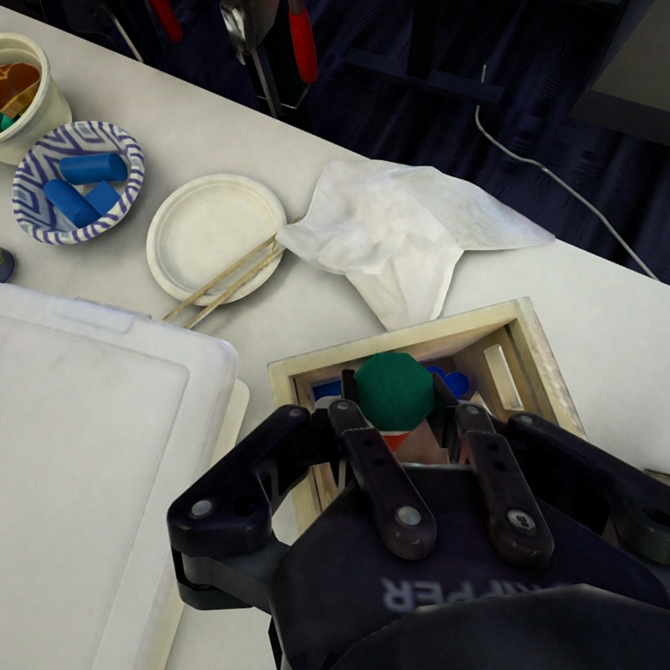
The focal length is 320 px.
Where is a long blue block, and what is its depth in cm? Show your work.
Position in the image: (55, 192)
Opposite edges: (61, 212), (80, 193)
Size in the image = sqrt((80 - 61)^2 + (212 - 193)^2) = 27 px
Actual size ≈ 2.9 cm
Distance from the camera = focal length * actual size / size in the image = 320 * 2.9 / 27 = 34.4 cm
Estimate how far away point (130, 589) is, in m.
0.17
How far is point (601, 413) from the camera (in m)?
0.27
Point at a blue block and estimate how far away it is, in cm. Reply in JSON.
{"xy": [91, 175], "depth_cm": 35.4}
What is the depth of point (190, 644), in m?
0.27
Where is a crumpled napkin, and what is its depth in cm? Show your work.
Position in the image: (409, 262)
Opposite edges: (368, 304), (457, 178)
Size in the image = sqrt((457 - 368)^2 + (304 - 178)^2) = 154 px
Actual size ≈ 14.3 cm
Distance from the camera = focal length * actual size / size in the image = 320 * 14.3 / 154 = 29.7 cm
